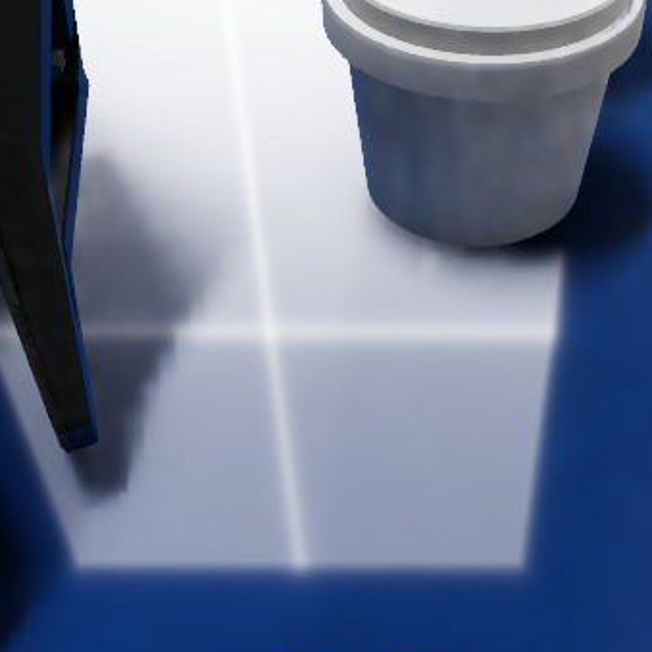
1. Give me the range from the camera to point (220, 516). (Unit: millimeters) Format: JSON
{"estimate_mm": 143}
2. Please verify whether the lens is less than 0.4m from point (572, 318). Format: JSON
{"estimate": true}
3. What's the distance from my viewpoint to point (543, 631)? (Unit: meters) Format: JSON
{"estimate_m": 0.126}
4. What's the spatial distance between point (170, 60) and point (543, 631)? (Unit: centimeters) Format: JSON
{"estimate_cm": 15.1}
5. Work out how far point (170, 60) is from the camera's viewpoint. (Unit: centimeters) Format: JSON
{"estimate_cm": 23.2}
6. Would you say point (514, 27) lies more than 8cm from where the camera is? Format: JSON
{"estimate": true}
